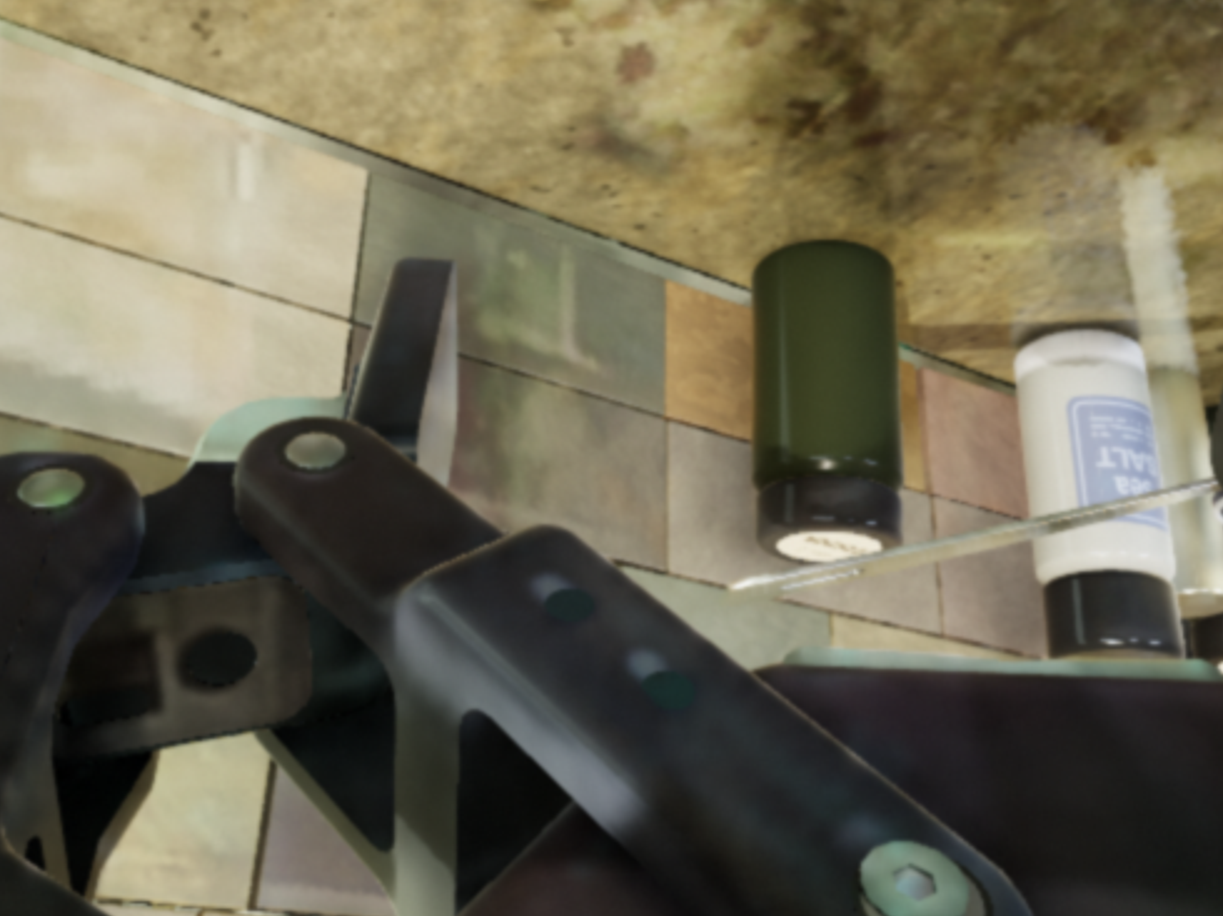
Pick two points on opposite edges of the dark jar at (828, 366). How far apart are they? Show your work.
Real size ≈ 4.4 cm
Opposite edges: (751, 366), (900, 366)
Apparent size = 900 − 751 = 149 px
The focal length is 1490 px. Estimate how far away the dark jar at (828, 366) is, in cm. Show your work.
Depth = focal length × real size ÷ apparent size = 1490 × 4.4 ÷ 149 = 44.0 cm
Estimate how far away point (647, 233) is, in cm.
45.2
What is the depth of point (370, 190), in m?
0.42
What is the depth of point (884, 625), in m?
0.46
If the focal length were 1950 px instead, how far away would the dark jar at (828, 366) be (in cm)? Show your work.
Depth = focal length × real size ÷ apparent size = 1950 × 4.4 ÷ 149 = 57.6 cm
